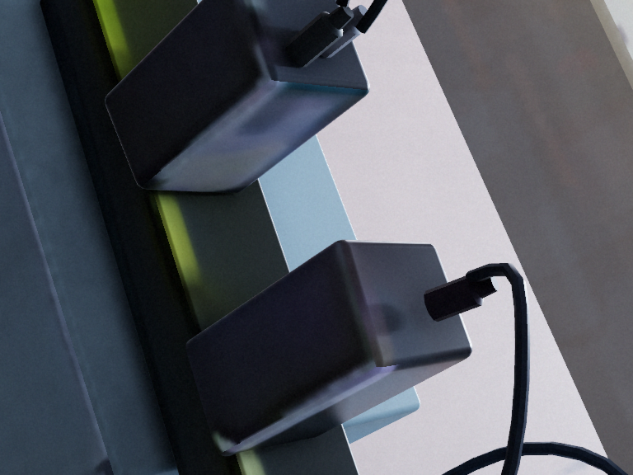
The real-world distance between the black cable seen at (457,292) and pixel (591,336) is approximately 1618 mm.
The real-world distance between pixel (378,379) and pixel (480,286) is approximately 34 mm.
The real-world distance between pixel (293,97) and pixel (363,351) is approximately 77 mm.
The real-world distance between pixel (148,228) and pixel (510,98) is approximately 1663 mm.
